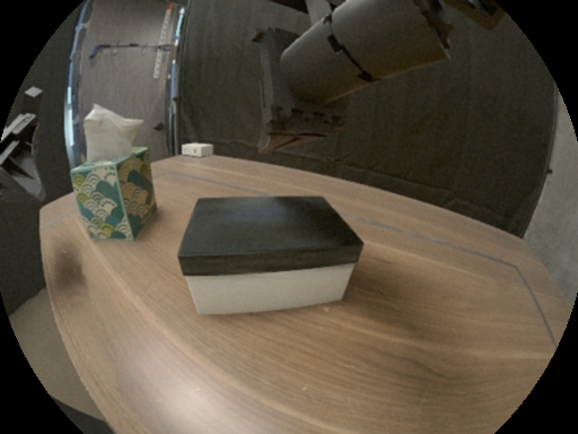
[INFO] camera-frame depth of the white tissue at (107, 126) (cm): 20
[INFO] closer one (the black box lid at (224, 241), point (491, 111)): black box lid at (224, 241)
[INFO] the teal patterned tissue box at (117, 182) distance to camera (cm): 22
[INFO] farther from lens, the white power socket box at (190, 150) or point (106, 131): white power socket box at (190, 150)
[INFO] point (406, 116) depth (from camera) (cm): 48
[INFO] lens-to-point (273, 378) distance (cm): 14
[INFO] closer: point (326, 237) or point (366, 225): point (326, 237)
